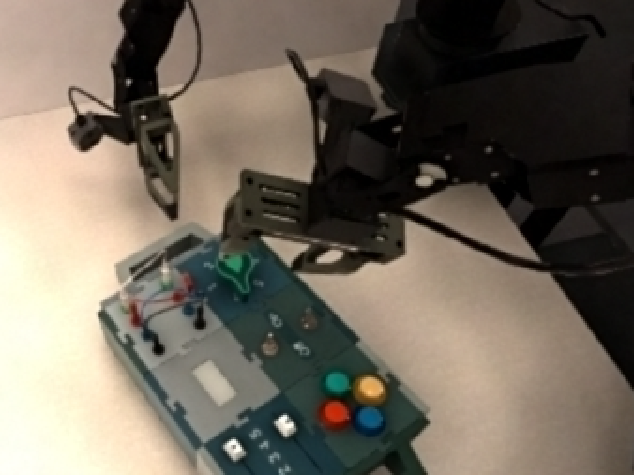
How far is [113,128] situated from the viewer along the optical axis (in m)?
0.726

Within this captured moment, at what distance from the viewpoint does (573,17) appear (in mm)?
837

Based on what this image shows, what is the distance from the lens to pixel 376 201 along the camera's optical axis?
0.395 metres

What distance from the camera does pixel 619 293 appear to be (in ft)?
5.016

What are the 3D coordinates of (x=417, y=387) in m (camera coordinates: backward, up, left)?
(-0.695, -0.183, -0.111)

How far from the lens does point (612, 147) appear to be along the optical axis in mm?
314

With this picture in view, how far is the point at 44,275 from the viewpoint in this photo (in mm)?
704

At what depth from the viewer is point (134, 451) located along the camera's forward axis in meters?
0.575

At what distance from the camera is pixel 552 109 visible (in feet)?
1.109

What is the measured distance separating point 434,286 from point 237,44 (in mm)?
509

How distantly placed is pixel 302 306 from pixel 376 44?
618 mm

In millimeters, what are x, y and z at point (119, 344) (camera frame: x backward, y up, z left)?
(-576, -117, 218)

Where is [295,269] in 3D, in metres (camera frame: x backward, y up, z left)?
(-0.561, -0.034, 0.026)

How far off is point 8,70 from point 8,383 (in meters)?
0.510

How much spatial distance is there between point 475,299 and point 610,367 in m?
0.162

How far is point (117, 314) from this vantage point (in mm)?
596
